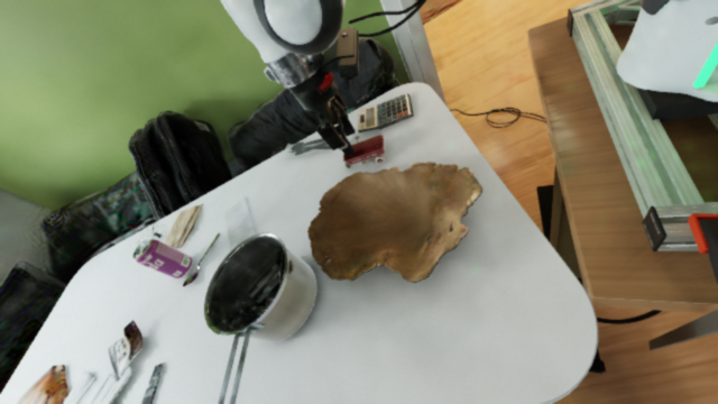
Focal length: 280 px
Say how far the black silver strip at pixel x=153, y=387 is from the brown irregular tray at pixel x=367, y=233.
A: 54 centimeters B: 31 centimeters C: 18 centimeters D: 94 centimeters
A
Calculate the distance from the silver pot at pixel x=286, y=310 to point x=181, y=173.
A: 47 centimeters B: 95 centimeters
B
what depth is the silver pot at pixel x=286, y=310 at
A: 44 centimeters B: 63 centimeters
A
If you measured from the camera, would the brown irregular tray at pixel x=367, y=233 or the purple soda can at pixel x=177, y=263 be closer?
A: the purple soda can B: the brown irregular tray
B
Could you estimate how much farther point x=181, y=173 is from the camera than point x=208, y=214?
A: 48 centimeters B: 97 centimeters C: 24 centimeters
C
